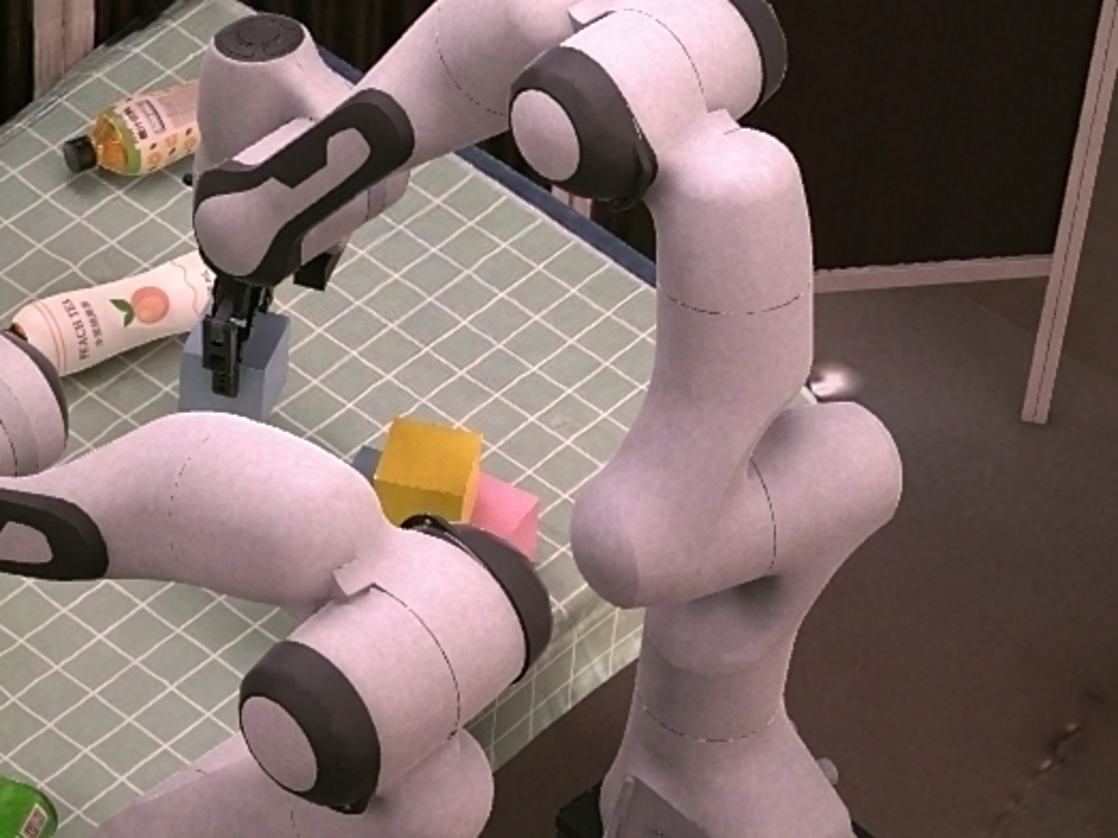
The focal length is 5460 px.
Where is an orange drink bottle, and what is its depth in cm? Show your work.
Location: (157, 125)
Opposite edges: (136, 95), (157, 168)
Span in pixels = √((157 - 136)² + (168 - 95)²) = 76 px
True span ≈ 6.4 cm
Depth = focal length · true span / span in pixels = 5460 · 6.4 / 76 = 459.8 cm
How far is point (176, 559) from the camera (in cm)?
342.1
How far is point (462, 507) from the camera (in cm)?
421.7
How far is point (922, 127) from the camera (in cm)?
527.9
